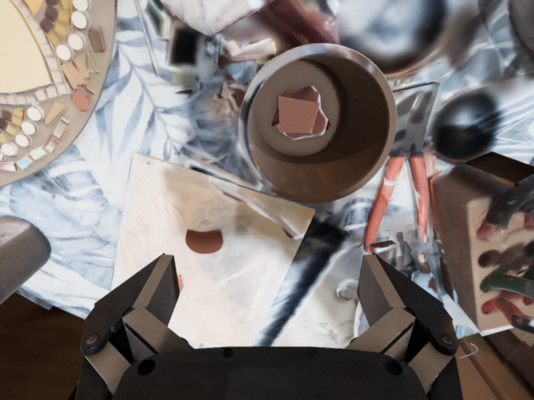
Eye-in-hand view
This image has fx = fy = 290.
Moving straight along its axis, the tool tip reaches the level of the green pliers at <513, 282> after 2.7 in.
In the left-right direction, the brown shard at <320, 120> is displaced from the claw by 2.2 in right.
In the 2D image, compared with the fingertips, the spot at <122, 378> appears lower.
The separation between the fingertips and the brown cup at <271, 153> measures 5.8 in.
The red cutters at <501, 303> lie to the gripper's right.
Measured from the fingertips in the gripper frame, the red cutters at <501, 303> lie 9.6 in right, 4.8 in down and 3.2 in forward.
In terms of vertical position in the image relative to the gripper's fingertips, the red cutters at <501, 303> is further down.
